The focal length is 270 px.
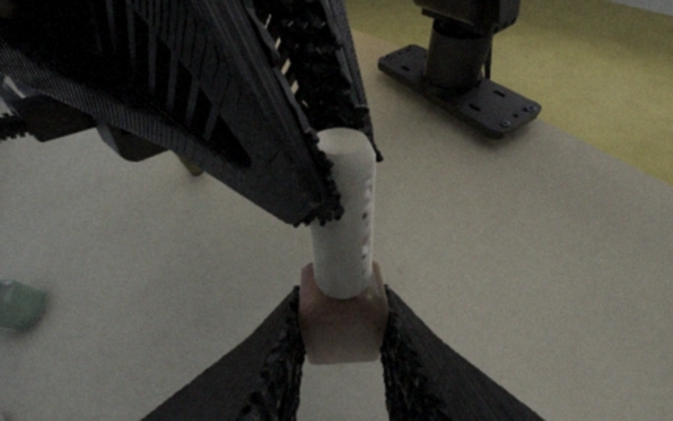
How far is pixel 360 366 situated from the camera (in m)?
0.177

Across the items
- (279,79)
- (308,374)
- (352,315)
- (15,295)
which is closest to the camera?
(279,79)

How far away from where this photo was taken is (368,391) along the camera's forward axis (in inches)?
6.66

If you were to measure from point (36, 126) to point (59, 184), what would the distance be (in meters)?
0.302

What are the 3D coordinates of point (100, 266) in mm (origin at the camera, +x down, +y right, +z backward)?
(50, -211, -238)

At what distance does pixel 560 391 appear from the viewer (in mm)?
161

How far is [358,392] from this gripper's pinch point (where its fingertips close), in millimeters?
110

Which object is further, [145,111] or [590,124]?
[590,124]

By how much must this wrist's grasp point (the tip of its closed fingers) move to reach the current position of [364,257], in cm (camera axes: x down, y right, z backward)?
(-2.1, 0.5, 3.3)

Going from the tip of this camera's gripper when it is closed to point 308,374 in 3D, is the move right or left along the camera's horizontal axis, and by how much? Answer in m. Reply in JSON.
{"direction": "left", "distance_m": 0.021}

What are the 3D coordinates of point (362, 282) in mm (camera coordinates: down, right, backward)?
(19, 7, -71)

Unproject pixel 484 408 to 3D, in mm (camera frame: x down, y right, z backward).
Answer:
(31, 23, -41)

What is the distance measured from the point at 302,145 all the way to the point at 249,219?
0.225 meters

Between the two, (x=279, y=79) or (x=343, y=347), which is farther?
(x=343, y=347)

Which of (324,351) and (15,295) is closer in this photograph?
(324,351)

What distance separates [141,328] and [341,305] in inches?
8.18

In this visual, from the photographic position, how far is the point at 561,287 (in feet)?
0.642

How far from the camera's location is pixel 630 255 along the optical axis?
0.672ft

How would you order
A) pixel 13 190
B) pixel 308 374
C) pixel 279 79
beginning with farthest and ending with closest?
pixel 13 190, pixel 308 374, pixel 279 79

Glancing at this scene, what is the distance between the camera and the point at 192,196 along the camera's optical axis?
27.7cm

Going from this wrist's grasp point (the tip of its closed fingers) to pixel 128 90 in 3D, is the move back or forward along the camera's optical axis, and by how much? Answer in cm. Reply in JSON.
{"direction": "back", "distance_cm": 4.3}

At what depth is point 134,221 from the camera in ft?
0.867

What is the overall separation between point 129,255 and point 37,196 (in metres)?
0.164

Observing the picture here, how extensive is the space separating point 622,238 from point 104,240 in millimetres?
452

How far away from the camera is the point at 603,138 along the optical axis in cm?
127.2

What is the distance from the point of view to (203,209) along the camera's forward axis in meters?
0.266

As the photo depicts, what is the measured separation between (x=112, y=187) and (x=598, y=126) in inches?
74.71
